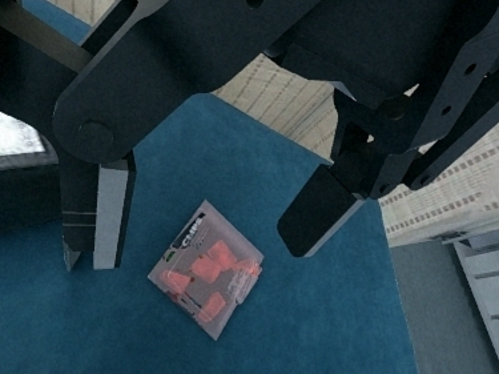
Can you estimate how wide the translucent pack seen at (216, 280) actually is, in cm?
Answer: 11 centimetres
